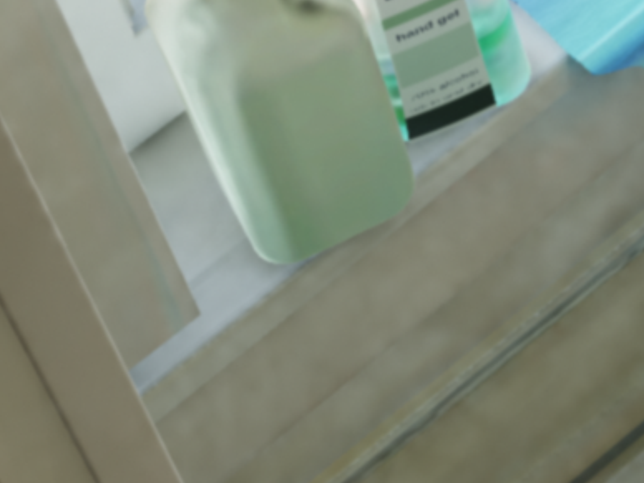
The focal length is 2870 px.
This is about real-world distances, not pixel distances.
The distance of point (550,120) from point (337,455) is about 0.2 m.
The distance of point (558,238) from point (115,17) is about 0.3 m.
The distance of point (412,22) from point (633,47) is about 0.1 m.
